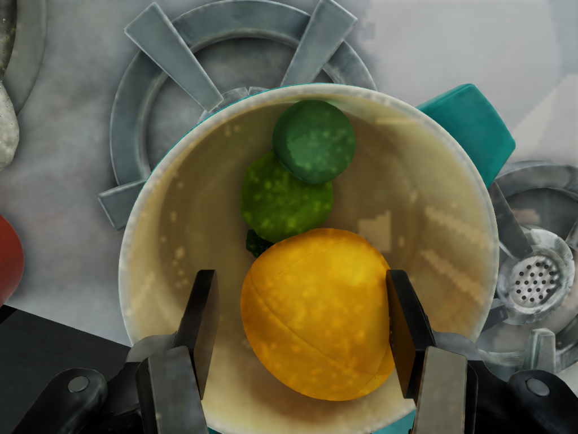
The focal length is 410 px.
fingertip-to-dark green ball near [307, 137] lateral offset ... 0.002 m to the right.
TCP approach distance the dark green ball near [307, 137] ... 0.010 m.
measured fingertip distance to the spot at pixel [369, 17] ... 0.132 m.
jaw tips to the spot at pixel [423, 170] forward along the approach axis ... 0.031 m.
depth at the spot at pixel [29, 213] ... 0.198 m.
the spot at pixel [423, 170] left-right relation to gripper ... Right.
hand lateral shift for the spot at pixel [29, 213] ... 0.130 m to the left.
